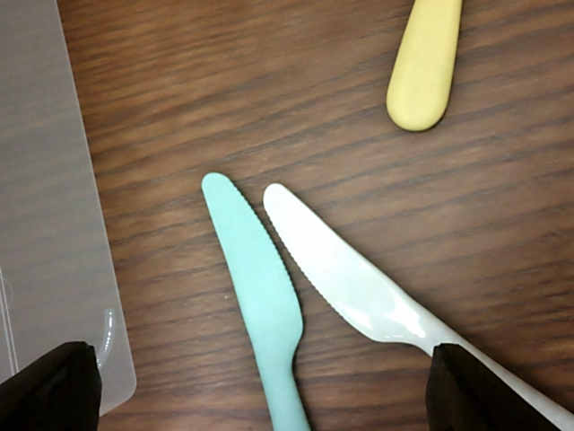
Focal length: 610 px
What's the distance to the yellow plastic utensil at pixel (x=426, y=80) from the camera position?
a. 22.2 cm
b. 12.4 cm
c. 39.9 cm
a
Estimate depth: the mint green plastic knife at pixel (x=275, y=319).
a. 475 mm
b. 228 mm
b
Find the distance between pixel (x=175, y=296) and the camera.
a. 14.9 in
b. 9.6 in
b
